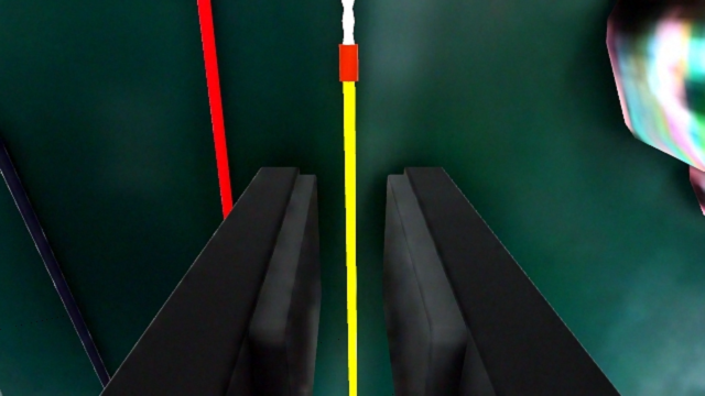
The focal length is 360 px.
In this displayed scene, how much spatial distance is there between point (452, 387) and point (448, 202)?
2.4 centimetres

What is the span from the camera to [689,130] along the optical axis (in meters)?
0.05

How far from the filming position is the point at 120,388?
24mm

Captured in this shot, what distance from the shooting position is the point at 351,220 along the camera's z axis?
0.237 feet

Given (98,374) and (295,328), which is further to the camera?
(98,374)

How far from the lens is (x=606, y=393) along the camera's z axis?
0.02 metres

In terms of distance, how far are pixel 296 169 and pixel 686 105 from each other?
0.06 metres

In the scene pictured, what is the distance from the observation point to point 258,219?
0.05m

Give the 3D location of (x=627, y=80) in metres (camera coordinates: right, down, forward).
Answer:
(0.045, -0.019, 0.059)

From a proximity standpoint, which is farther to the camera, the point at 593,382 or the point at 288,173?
the point at 288,173

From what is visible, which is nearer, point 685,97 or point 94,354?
point 685,97

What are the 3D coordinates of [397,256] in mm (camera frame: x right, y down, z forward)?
(6, 8, 51)

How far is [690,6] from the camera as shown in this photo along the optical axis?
44mm

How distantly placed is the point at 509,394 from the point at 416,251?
1.8 cm

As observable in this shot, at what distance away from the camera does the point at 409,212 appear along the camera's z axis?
0.161 ft

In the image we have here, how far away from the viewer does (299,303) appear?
3.9cm
